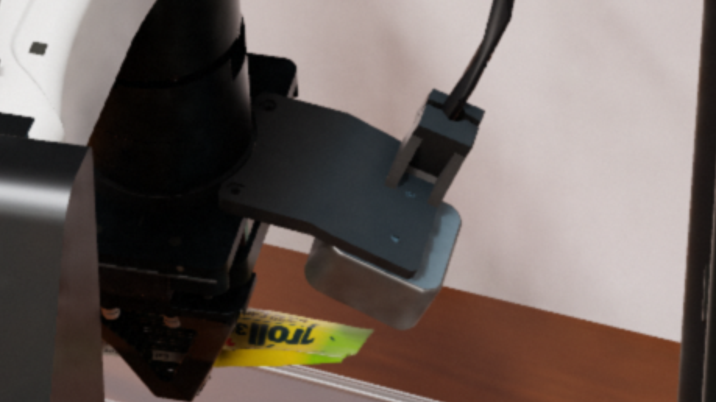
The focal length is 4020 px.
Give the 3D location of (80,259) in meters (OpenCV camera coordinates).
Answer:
(-0.072, 0.015, 1.045)

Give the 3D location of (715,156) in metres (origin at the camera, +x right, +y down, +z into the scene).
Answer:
(0.056, -0.007, 0.635)

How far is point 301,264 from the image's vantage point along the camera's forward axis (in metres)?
1.72

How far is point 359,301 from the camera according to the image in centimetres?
132.4

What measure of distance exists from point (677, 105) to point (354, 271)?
1.098ft

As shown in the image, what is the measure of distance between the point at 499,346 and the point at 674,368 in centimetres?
7.3

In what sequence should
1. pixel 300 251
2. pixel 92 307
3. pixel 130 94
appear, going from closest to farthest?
pixel 92 307 < pixel 130 94 < pixel 300 251

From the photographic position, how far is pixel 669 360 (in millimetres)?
1668

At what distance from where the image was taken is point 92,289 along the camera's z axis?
106.2 centimetres

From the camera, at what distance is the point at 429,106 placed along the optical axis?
1324 mm

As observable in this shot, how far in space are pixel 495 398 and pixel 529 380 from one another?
1.9 cm

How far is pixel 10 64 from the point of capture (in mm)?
1069

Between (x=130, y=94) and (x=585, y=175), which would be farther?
(x=585, y=175)

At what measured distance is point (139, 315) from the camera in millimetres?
1364

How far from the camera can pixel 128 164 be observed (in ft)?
4.29

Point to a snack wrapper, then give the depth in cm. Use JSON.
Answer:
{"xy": [308, 340], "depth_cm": 137.8}

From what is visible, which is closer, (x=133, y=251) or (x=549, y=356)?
(x=133, y=251)

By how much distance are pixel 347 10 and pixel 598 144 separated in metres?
0.12
